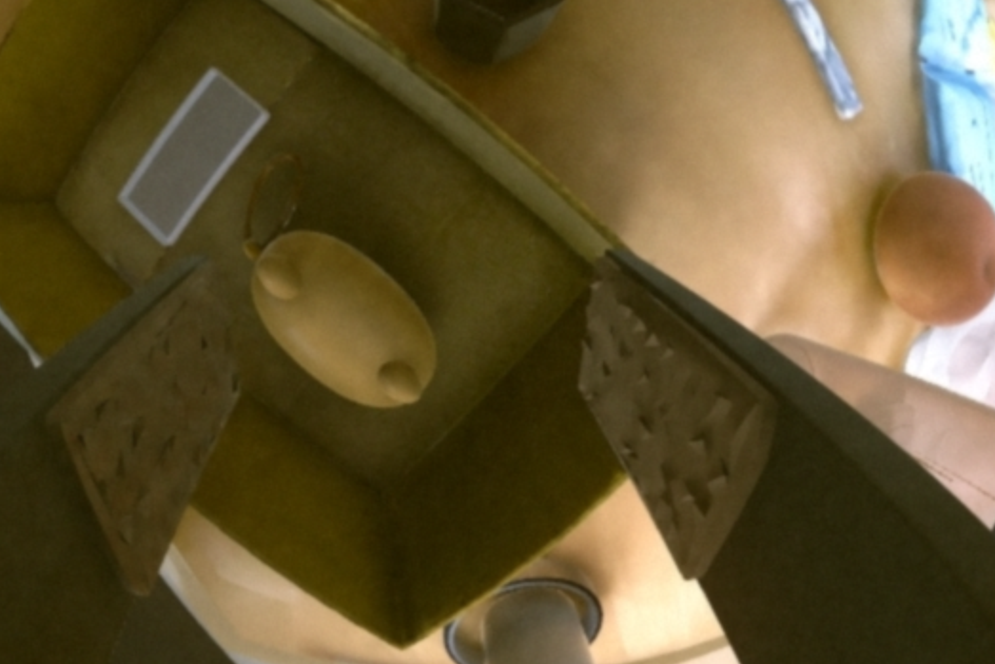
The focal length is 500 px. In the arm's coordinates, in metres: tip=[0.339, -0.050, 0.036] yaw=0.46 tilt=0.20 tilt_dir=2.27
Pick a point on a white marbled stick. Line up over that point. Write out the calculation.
White marbled stick: pixel (803, 19)
Where the gripper would land: (419, 261)
Offset right in the picture ≈ 0.174 m
Offset up in the picture ≈ 0.116 m
Picture right, in the arm's axes = (cos(yaw), sin(yaw)) = (cos(0.46), sin(0.46)) = (0.896, 0.444)
Picture up, in the arm's axes = (-sin(yaw), cos(yaw)) = (-0.444, 0.896)
Move = offset right · picture right + offset up · picture up = 0.174 · (0.896, 0.444) + 0.116 · (-0.444, 0.896) = (0.104, 0.181) m
Goal = tip + move = (0.339, -0.050) + (0.104, 0.181) = (0.443, 0.131) m
Distance to move = √(0.104² + 0.181²) = 0.209 m
Lined up to begin with (within 0.02 m)? 0.209 ≥ 0.02, so no
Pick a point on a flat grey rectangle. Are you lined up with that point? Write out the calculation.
Flat grey rectangle: pixel (185, 145)
Where the gripper would land: (419, 261)
Offset right in the picture ≈ -0.086 m
Offset up in the picture ≈ 0.046 m
Picture right, in the arm's axes = (cos(yaw), sin(yaw)) = (cos(0.46), sin(0.46)) = (0.896, 0.444)
Picture up, in the arm's axes = (-sin(yaw), cos(yaw)) = (-0.444, 0.896)
Move = offset right · picture right + offset up · picture up = -0.086 · (0.896, 0.444) + 0.046 · (-0.444, 0.896) = (-0.097, 0.003) m
Goal = tip + move = (0.339, -0.050) + (-0.097, 0.003) = (0.242, -0.047) m
Distance to move = √((-0.097)² + 0.003²) = 0.097 m
Lined up (within 0.02 m)? 0.097 ≥ 0.02, so no
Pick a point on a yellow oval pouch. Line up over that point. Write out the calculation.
Yellow oval pouch: pixel (320, 314)
Where the gripper would land: (419, 261)
Offset right in the picture ≈ -0.026 m
Offset up in the picture ≈ -0.009 m
Picture right, in the arm's axes = (cos(yaw), sin(yaw)) = (cos(0.46), sin(0.46)) = (0.896, 0.444)
Picture up, in the arm's axes = (-sin(yaw), cos(yaw)) = (-0.444, 0.896)
Move = offset right · picture right + offset up · picture up = -0.026 · (0.896, 0.444) + (-0.009) · (-0.444, 0.896) = (-0.019, -0.020) m
Goal = tip + move = (0.339, -0.050) + (-0.019, -0.020) = (0.320, -0.070) m
Distance to move = √((-0.019)² + (-0.020)²) = 0.028 m
Lined up to begin with (within 0.02 m)? 0.028 ≥ 0.02, so no
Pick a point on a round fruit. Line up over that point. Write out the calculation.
Round fruit: pixel (957, 271)
Where the gripper would land: (419, 261)
Offset right in the picture ≈ 0.225 m
Offset up in the picture ≈ 0.008 m
Picture right, in the arm's axes = (cos(yaw), sin(yaw)) = (cos(0.46), sin(0.46)) = (0.896, 0.444)
Picture up, in the arm's axes = (-sin(yaw), cos(yaw)) = (-0.444, 0.896)
Move = offset right · picture right + offset up · picture up = 0.225 · (0.896, 0.444) + 0.008 · (-0.444, 0.896) = (0.198, 0.107) m
Goal = tip + move = (0.339, -0.050) + (0.198, 0.107) = (0.537, 0.057) m
Distance to move = √(0.198² + 0.107²) = 0.225 m
Lined up to begin with (within 0.02 m)? 0.225 ≥ 0.02, so no
